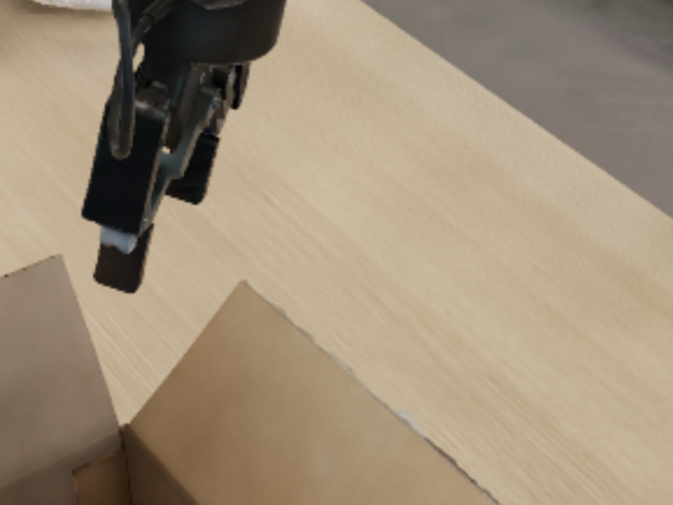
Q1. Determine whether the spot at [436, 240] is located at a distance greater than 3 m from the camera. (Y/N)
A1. N

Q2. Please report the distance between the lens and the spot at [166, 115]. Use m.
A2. 0.74

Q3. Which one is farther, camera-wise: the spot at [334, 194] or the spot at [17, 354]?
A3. spot at [334, 194]

